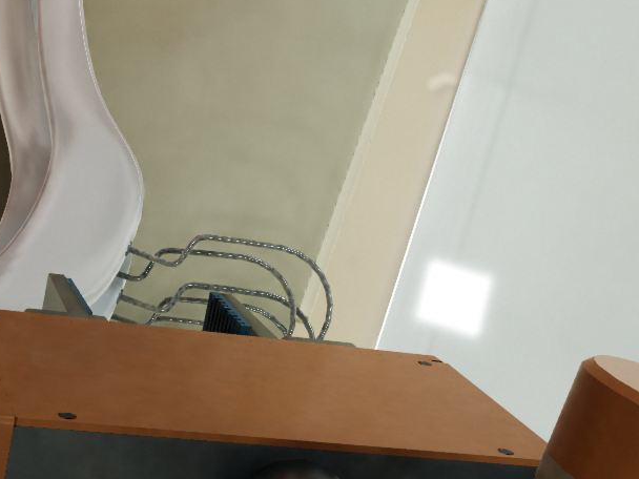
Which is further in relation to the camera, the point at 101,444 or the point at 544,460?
the point at 101,444

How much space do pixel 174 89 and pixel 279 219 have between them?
9.4 cm

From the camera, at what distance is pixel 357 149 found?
1486mm

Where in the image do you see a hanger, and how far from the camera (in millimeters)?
[71,234], 627 millimeters

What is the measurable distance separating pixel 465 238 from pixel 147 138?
1.011m

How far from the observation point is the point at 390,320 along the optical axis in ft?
5.459

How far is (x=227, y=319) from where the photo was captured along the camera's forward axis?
500 millimetres

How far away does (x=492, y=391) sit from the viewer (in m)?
1.644

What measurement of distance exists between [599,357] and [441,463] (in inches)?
5.45

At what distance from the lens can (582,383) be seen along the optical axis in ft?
0.750

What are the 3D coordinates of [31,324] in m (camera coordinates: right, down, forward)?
(-0.082, 0.024, 0.400)

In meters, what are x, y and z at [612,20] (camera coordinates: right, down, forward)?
(0.389, -0.291, 1.902)

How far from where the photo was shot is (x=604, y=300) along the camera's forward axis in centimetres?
171.7

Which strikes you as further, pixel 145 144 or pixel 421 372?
pixel 145 144

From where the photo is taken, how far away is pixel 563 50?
1.869m

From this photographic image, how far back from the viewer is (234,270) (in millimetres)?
727

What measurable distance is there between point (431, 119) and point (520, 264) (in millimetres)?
211

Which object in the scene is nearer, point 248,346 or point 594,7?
point 248,346
